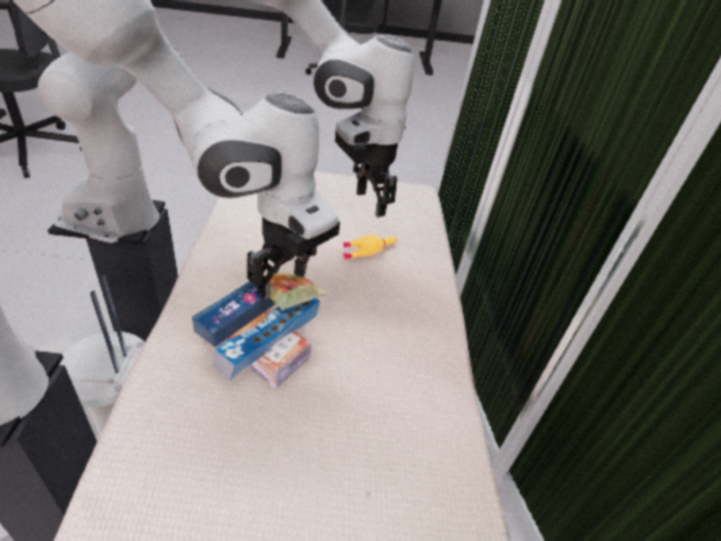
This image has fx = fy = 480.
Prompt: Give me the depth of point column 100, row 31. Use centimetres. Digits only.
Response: 46.7

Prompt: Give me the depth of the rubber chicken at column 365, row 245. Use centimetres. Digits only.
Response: 112.1

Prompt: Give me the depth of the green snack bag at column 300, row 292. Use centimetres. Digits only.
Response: 84.6

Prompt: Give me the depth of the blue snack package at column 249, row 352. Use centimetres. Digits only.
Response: 78.2

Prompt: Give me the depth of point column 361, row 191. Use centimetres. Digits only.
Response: 108.6

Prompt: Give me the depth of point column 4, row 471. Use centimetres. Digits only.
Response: 77.6

